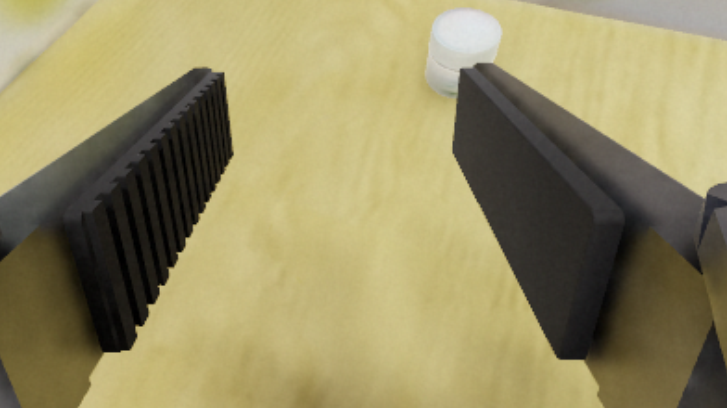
If you want to line up with the spot at pixel (293,86), is it a left or a right move?
Answer:
left
How far must you still advance to be level with the spot at pixel (293,86)? Say it as you would aloud.
Answer:
fifteen centimetres
